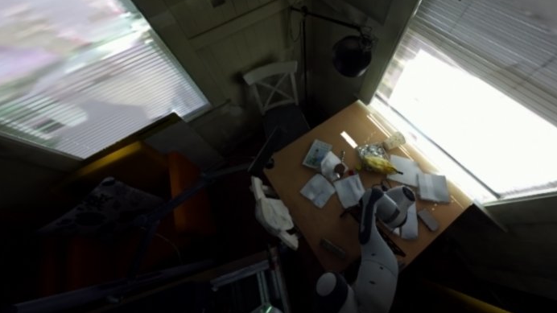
**Width across the white paper at pixel 315,187, please.
[1] 27.3 in
[2] 6.1 in
[3] 10.1 in
[4] 16.6 in**
[2]

**Depth of the white paper at pixel 315,187 from the viewer?
[1] 45.0 in
[2] 23.3 in
[3] 86.9 in**
[1]

**Which would the camera see as farther away: the cushion or the floor lamp at pixel 354,53?
[1] the cushion
[2] the floor lamp**
[1]

